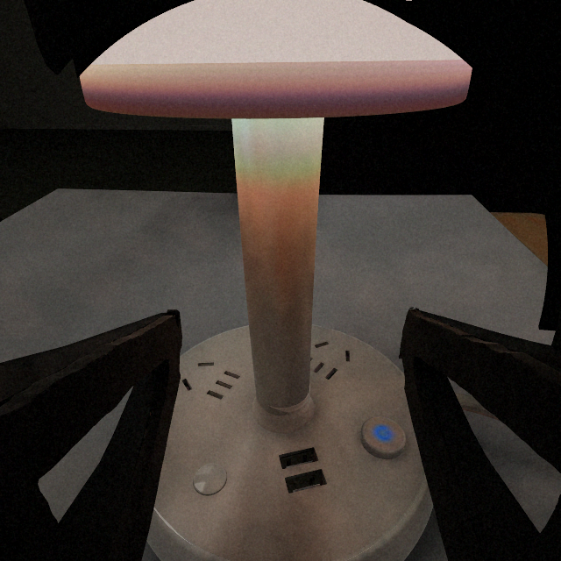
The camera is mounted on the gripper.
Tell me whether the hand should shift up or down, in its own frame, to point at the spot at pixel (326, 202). down
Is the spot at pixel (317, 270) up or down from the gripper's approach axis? down
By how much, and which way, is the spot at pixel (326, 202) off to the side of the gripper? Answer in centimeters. 5.0 centimeters to the right
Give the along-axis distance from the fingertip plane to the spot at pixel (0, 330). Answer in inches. 4.5 inches
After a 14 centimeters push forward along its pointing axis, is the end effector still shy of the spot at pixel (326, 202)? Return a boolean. true
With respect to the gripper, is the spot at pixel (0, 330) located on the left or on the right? left
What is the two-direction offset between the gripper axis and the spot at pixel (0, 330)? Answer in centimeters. 17.8 centimeters to the left, 7.9 centimeters down
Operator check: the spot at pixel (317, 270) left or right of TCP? right
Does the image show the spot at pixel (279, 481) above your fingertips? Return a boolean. false
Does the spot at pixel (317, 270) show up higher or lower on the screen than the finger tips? higher
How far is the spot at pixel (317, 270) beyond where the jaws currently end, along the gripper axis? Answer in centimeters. 19.1 centimeters
